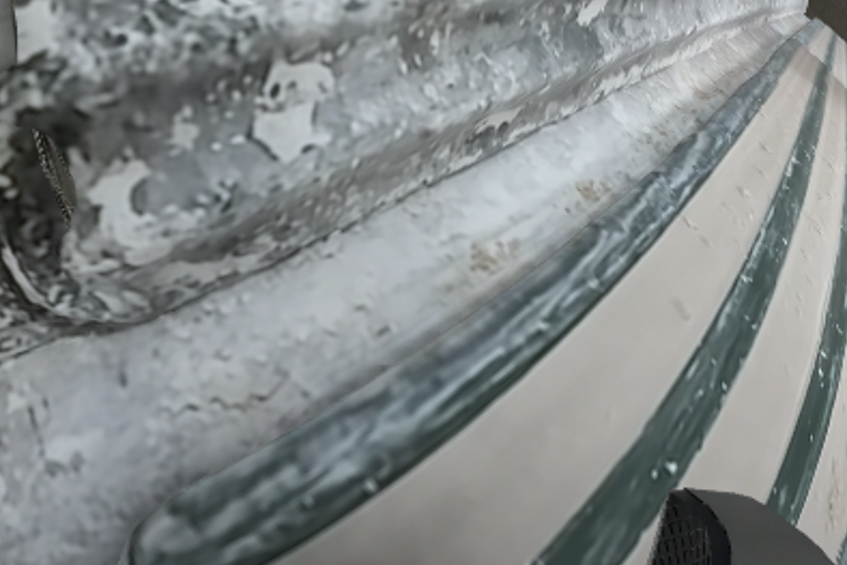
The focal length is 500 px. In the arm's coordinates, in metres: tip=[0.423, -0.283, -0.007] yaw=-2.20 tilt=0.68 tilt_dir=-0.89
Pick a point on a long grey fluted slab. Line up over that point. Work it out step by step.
Long grey fluted slab: at (177, 71)
Where the gripper would land: (291, 557)
Error right in the image ≈ -0.042 m
Error up in the image ≈ 0.102 m
Image right, in the arm's axes = (cos(yaw), sin(yaw)) = (cos(-2.20), sin(-2.20)) = (-0.589, -0.808)
Image up, in the arm's axes = (-sin(yaw), cos(yaw)) = (0.808, -0.589)
Move = error right × image right + error up × image up = -0.042 × (-0.589, -0.808) + 0.102 × (0.808, -0.589) = (0.107, -0.026) m
Goal = tip + move = (0.423, -0.283) + (0.107, -0.026) = (0.530, -0.309) m
Length of the move = √(0.107² + (-0.026)²) = 0.110 m
Lined up before moving (within 0.02 m)? 0.110 ≥ 0.02, so no
